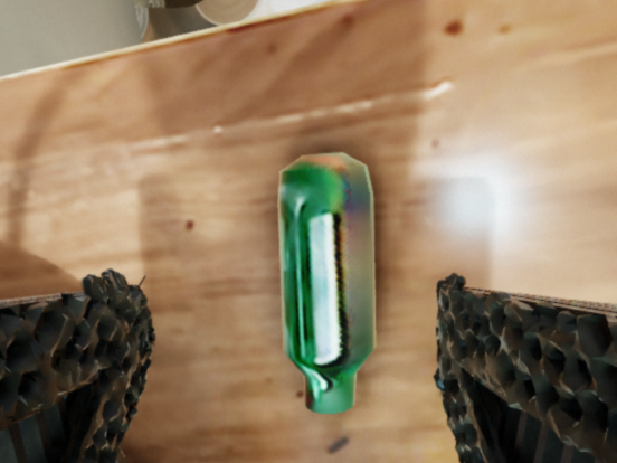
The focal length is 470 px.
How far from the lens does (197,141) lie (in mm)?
150

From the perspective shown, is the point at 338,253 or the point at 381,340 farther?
the point at 381,340

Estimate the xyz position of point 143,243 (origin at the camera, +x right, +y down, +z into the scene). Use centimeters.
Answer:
(-5.5, 0.4, 15.8)

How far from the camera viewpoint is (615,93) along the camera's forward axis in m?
0.127

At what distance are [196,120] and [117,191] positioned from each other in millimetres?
36

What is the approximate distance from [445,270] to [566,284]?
3.4 cm

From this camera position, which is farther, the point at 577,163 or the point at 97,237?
the point at 97,237

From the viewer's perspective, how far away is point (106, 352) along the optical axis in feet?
0.246

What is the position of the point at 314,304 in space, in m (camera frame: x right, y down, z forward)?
(0.002, 0.020, 0.126)

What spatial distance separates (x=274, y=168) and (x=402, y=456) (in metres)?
0.101

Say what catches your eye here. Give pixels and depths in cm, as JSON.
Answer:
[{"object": "small green cylinder", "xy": [334, 303], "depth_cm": 12.5}]

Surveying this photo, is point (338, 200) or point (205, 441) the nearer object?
point (338, 200)

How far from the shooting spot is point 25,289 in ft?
0.554

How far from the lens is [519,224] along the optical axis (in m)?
0.135

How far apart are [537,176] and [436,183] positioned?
27 mm

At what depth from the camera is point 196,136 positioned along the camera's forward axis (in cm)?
15.0

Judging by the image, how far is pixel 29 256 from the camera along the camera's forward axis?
167mm

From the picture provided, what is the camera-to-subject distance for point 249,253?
5.96 inches
